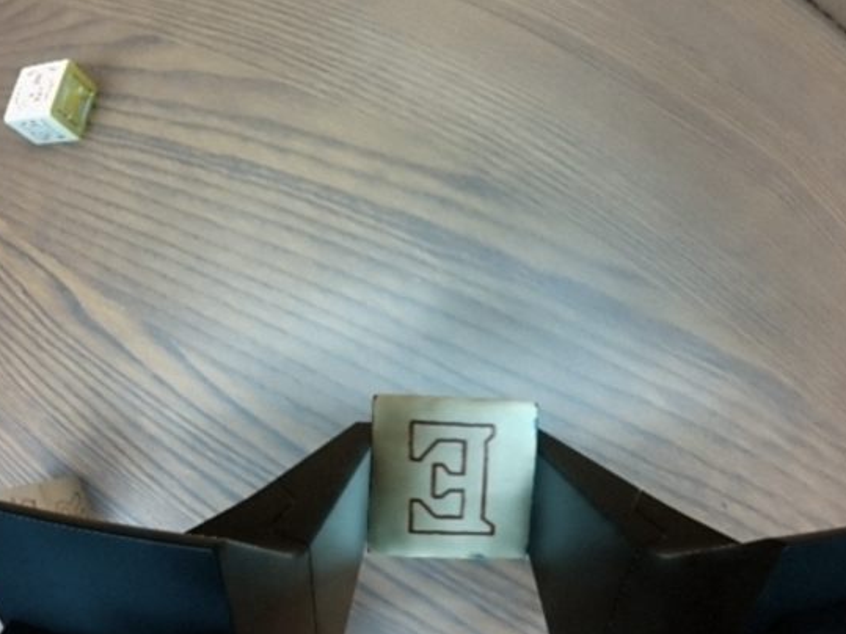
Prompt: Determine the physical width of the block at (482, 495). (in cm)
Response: Roughly 3.0 cm.

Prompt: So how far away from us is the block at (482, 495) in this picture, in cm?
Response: About 9.2 cm.

